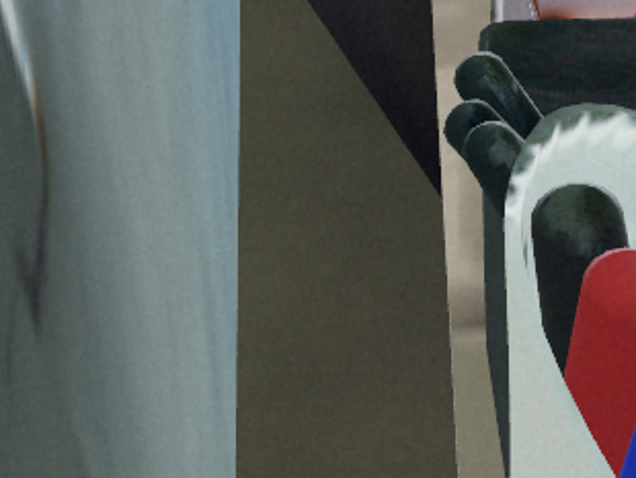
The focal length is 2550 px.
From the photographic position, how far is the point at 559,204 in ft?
1.410

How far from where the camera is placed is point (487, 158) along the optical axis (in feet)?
1.661

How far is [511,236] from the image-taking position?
0.441m

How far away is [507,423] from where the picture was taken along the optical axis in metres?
0.597

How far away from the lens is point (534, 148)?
18.07 inches

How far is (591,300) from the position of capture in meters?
0.413

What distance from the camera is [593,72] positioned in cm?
60.6

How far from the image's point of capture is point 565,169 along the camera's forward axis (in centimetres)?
47.7

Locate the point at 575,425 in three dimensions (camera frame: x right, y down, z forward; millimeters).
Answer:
(43, 31, 429)

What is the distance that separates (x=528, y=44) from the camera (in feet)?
1.969

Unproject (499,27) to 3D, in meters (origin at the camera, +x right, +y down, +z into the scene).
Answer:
(0.043, -0.050, 0.596)
